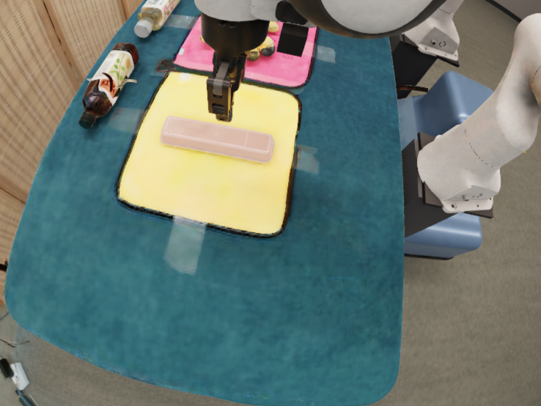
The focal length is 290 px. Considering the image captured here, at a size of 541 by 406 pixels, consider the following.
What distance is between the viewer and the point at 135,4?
126.3 cm

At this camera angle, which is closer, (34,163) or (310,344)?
(310,344)

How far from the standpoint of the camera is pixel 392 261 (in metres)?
0.468

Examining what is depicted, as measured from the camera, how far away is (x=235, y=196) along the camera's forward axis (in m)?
0.470

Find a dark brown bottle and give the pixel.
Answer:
[108,74]

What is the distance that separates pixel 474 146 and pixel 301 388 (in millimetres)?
479

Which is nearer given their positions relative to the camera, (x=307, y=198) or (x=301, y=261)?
(x=301, y=261)

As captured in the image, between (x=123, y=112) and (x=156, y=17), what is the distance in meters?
0.247

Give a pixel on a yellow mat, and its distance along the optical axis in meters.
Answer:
(218,200), 0.464 meters

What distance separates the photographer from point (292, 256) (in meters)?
0.452

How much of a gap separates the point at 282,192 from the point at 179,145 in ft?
0.639

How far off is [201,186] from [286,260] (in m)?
0.180

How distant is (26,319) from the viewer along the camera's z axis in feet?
1.154

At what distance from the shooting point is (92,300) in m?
0.387

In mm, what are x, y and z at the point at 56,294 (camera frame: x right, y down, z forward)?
(-356, 154, 377)

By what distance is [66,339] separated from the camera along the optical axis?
357 millimetres

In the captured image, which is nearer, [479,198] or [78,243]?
[78,243]

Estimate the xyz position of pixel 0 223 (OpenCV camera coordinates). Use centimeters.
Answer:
(-112.5, 10.8, 84.7)

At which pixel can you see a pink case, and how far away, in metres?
(179, 132), 0.465 metres

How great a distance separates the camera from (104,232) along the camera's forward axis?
424 mm
